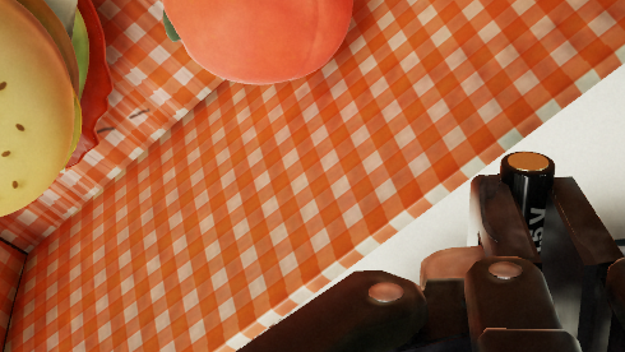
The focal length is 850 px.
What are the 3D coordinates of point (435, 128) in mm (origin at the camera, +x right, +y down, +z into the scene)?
(30, -12, 206)

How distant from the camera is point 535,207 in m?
0.159

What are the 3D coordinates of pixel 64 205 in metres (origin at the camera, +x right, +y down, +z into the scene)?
(-0.085, 0.010, 0.295)

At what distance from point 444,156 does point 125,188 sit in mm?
125

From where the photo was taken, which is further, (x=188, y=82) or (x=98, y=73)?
(x=188, y=82)

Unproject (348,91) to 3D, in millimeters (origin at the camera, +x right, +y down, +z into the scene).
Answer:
(10, -23, 234)

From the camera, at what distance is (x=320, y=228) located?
0.704 ft

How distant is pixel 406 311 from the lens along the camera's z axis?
11.6 cm

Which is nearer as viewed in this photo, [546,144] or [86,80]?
[86,80]

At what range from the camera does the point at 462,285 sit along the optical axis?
0.435 feet

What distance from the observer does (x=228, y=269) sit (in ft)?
0.749

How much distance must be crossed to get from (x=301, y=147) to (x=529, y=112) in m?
0.069

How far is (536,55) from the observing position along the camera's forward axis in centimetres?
19.7

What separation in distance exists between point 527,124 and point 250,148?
0.089 metres

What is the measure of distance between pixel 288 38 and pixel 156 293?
82mm

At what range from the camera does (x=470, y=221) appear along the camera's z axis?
16.7 centimetres

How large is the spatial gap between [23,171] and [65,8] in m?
0.047

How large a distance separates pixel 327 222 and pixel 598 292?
91 mm

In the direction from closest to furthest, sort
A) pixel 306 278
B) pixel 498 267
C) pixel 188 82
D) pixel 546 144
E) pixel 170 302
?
1. pixel 498 267
2. pixel 306 278
3. pixel 170 302
4. pixel 188 82
5. pixel 546 144

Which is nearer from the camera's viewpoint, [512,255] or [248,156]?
[512,255]

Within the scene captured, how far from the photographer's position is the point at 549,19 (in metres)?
0.200

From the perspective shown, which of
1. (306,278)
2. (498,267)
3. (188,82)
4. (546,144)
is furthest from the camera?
(546,144)

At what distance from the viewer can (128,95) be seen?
27.9 centimetres
